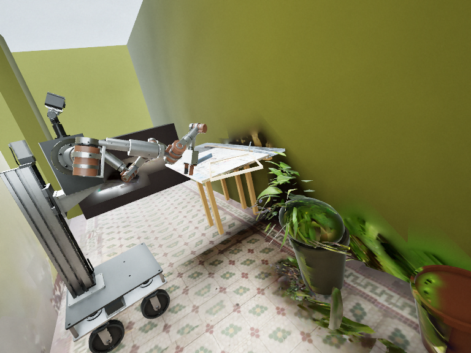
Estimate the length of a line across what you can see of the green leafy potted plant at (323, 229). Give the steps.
Physical span ≈ 35.8 cm
Edge pixels: (293, 250), (341, 218)
Span in the image = √((341 − 293)² + (250 − 218)²) = 58 px
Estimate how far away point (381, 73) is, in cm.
108.6
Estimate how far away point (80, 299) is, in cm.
125.8
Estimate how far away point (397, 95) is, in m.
1.067
